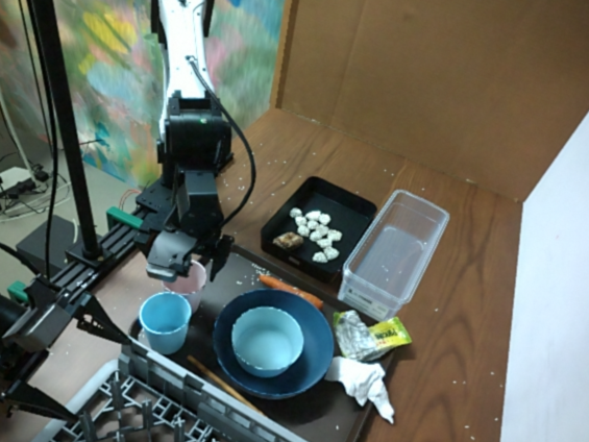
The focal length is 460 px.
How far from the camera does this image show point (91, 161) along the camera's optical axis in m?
2.166

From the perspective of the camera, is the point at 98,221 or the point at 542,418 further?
the point at 98,221

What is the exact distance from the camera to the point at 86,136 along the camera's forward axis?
2.077 metres

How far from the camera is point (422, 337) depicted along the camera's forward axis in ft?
2.887

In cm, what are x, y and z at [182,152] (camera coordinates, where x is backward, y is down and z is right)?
(-60.0, -8.9, -14.6)

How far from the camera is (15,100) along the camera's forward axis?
216.1 centimetres

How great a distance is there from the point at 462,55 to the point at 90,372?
1054 mm

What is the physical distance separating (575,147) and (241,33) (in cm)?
99.5

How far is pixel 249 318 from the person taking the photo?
2.593ft

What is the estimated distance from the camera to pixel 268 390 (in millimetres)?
734

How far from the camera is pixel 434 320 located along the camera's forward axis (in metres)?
0.915

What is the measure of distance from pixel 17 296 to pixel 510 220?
1136mm

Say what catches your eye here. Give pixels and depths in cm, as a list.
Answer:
- blue cup (163, 309): 75.6 cm
- clear plastic bin (385, 278): 96.8 cm
- white crumpled tissue (361, 386): 73.8 cm
- black bin (354, 221): 108.5 cm

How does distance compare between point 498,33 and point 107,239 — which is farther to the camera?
point 498,33

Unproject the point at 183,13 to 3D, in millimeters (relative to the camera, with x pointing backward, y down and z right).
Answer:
(-633, -287, -153)

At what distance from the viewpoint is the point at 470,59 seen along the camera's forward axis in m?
1.115

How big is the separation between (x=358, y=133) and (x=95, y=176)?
1363mm

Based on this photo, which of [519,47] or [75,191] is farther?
[519,47]
